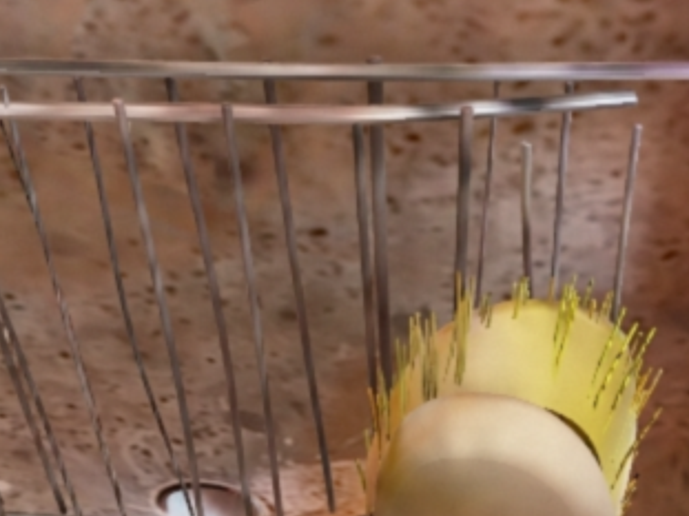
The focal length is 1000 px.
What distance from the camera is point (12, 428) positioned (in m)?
0.370

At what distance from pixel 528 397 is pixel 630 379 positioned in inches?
1.26

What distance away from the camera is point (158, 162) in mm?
260

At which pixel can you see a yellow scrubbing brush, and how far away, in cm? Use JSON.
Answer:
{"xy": [521, 452], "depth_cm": 17.4}

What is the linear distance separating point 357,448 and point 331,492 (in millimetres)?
54

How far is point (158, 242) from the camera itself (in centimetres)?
28.5

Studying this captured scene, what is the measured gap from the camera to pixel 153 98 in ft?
0.798

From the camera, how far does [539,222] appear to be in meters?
0.264

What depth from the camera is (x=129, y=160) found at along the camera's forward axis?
0.198m

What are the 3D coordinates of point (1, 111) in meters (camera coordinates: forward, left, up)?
(0.197, 0.066, 0.028)

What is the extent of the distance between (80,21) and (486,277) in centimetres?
13.0

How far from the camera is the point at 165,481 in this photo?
0.390 meters

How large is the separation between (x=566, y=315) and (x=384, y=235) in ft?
0.186

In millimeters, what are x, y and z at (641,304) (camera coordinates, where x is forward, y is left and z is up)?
(286, -87, -14)

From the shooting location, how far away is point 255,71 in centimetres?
19.8
